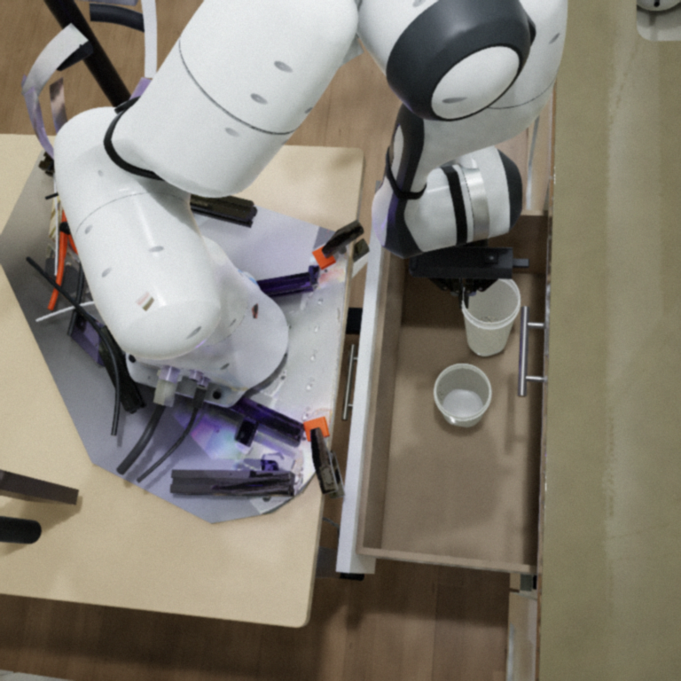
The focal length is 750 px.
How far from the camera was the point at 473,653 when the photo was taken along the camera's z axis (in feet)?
5.273

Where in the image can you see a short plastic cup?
[467, 402]

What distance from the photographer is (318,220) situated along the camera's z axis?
110.2cm

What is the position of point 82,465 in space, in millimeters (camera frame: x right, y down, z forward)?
(-358, 174, 1046)

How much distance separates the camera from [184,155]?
1.879ft

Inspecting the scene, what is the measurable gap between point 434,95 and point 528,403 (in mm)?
876

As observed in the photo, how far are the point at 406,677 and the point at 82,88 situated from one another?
182.6 cm

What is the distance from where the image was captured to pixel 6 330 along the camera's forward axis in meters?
1.129

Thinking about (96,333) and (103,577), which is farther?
(96,333)

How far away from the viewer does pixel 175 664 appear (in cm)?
169.6

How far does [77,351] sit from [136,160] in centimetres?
54.3

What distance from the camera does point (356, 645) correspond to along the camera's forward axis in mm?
1648

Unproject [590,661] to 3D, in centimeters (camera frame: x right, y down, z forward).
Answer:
(25.0, 32.0, 75.1)

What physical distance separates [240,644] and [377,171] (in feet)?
3.962

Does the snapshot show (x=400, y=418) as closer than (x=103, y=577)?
No

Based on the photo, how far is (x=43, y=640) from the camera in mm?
1758

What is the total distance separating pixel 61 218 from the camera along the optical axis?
1157mm

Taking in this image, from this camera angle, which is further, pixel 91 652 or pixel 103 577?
pixel 91 652
